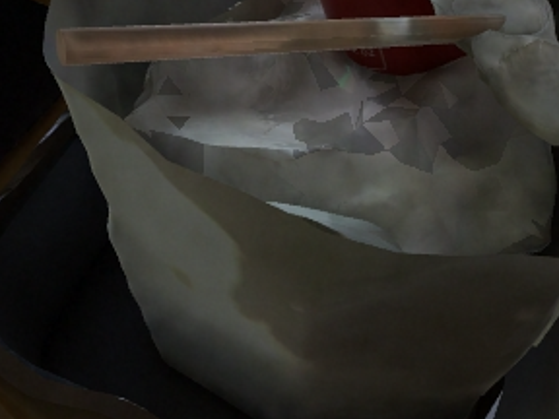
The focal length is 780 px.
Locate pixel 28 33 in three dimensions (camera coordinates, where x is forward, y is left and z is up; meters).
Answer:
(1.172, 0.363, 0.256)

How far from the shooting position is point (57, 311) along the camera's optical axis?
392 mm

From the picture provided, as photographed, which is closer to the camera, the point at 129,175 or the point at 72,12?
the point at 129,175

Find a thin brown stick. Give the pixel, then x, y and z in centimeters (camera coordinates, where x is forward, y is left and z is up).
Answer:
(193, 39), at (16.5, 1.8, 3.5)

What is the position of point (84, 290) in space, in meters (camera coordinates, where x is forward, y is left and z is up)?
(0.404, 0.097, -0.040)

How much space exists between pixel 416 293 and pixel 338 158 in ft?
0.190

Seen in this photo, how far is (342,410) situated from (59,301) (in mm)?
161

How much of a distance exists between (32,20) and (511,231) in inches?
42.65

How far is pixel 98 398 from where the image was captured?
278 mm

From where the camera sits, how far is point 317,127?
0.887ft

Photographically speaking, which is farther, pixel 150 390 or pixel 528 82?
pixel 150 390

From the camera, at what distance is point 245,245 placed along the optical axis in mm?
217

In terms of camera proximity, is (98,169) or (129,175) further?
(98,169)

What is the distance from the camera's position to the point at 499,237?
0.242 m

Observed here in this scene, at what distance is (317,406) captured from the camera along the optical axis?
30.4 centimetres

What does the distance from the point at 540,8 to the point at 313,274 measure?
0.315 ft

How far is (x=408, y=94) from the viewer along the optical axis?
0.284 m

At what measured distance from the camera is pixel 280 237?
0.204m
